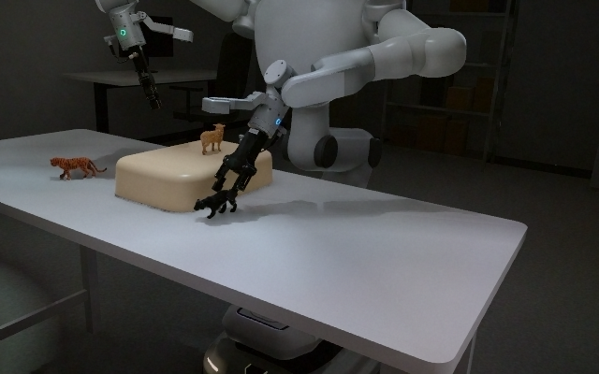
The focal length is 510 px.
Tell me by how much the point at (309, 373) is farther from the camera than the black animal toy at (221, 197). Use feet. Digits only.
2
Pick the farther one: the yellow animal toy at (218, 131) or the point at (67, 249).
point at (67, 249)
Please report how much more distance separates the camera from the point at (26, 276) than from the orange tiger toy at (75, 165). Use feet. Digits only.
4
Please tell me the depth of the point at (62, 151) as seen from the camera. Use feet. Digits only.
5
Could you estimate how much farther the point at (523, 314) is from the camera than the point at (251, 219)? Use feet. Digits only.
4
